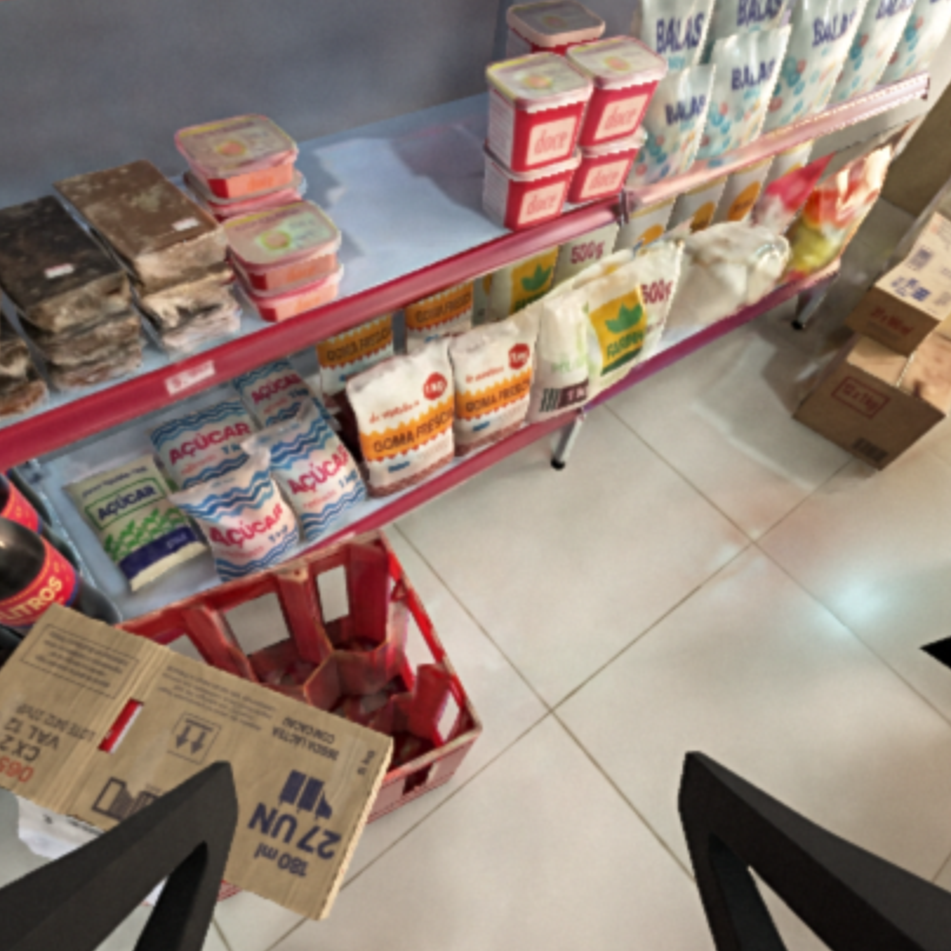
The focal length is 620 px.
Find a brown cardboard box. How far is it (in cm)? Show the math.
Pixel: (914, 391)
Edge pixels: (835, 355), (941, 420)
Size in the image = √((941 - 835)² + (420 - 355)²) = 124 px
True size ≈ 27.0 cm
Distance = focal length · true size / size in the image = 620 · 27.0 / 124 = 135.0 cm
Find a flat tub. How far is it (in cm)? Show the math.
Pixel: (311, 245)
Edge pixels: (233, 258), (336, 227)
Size in the image = √((336 - 233)² + (258 - 227)²) = 108 px
True size ≈ 11.7 cm
Distance = focal length · true size / size in the image = 620 · 11.7 / 108 = 67.2 cm
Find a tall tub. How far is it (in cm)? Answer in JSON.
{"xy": [610, 62], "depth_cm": 74.5}
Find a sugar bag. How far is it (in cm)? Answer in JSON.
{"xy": [147, 542], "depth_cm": 90.9}
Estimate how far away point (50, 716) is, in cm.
57.7
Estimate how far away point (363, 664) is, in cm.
93.1
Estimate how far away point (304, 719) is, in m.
0.606
